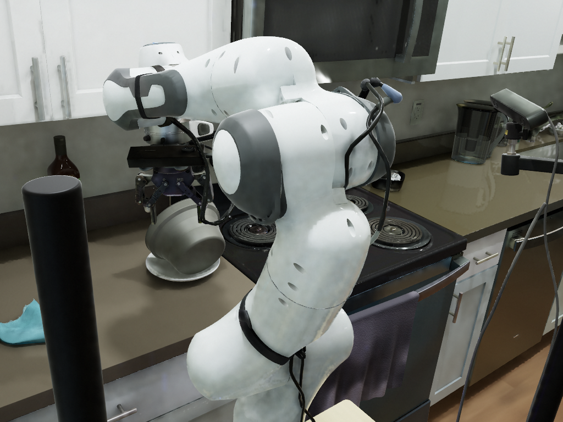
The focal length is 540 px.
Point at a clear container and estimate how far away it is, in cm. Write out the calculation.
Position in the image: (467, 139)
Edges: (477, 164), (483, 105)
Size in the image = sqrt((483 - 477)**2 + (164 - 105)**2) = 59 px
Physical size ~ 27.1 cm
Distance from the camera = focal length * physical size / size in the image = 540 * 27.1 / 59 = 248.0 cm
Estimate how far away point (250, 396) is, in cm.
82.9
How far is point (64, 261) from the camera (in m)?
0.306
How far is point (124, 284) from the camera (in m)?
1.407
